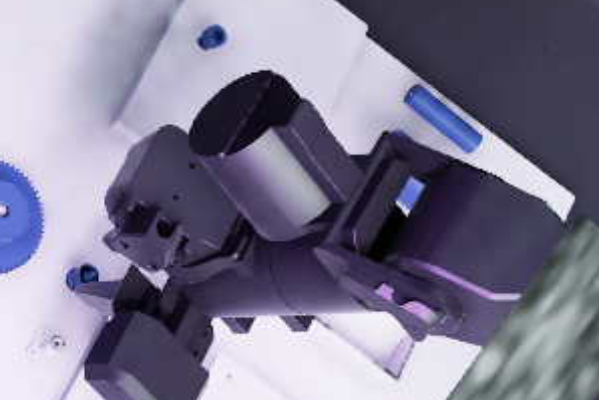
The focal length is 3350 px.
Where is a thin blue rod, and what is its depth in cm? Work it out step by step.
Location: (457, 133)
Opposite edges: (408, 90), (478, 147)
Size in the image = √((478 - 408)² + (147 - 90)²) = 90 px
Real size ≈ 5.2 cm
Distance = focal length · real size / size in the image = 3350 · 5.2 / 90 = 193.6 cm
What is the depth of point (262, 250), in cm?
165.2
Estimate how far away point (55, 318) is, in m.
1.792
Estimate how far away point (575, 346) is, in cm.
112.5
